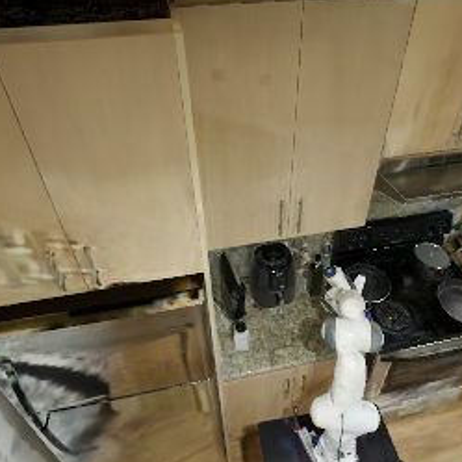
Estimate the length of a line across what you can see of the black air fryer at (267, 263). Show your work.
Physical size ≈ 26.4 cm
Edge pixels: (261, 245), (276, 290)
Size in pixels = √((276 − 261)² + (290 − 245)²) = 47 px
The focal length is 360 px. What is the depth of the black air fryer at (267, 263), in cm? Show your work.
Distance from the camera = focal length × physical size / size in pixels = 360 × 26.4 / 47 = 202.2 cm
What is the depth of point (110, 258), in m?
1.12
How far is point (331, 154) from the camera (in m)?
1.53
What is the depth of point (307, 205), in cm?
166.6
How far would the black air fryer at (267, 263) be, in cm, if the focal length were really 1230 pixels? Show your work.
Distance from the camera = focal length × physical size / size in pixels = 1230 × 26.4 / 47 = 690.9 cm
